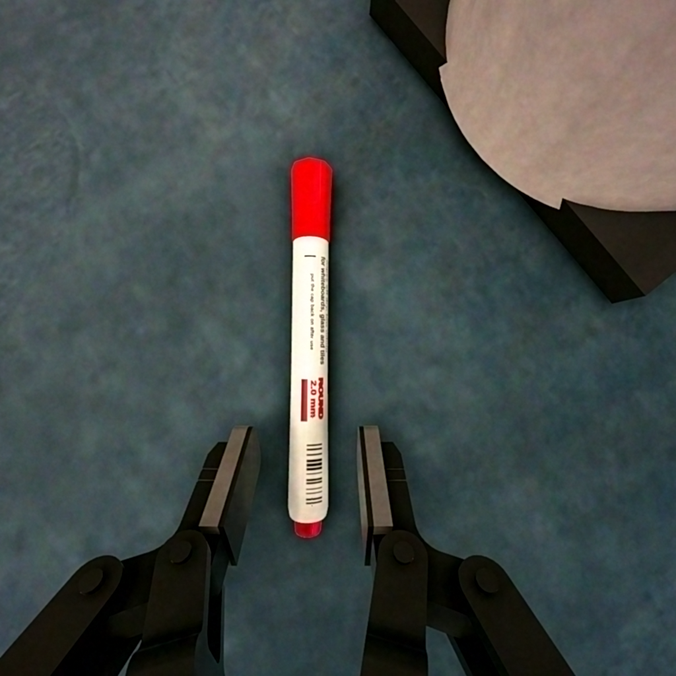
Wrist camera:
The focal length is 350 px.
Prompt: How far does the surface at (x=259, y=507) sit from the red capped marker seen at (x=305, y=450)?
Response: ~1.5 inches

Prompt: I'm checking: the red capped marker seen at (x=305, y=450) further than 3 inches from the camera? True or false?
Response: true

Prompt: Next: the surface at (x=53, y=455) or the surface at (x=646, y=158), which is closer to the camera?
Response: the surface at (x=646, y=158)

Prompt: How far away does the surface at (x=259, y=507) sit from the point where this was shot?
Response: ~5.6 inches

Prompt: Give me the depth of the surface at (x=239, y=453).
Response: ~4.4 inches

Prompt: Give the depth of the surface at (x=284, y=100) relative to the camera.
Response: ~6.2 inches

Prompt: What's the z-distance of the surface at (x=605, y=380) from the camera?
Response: ~5.9 inches

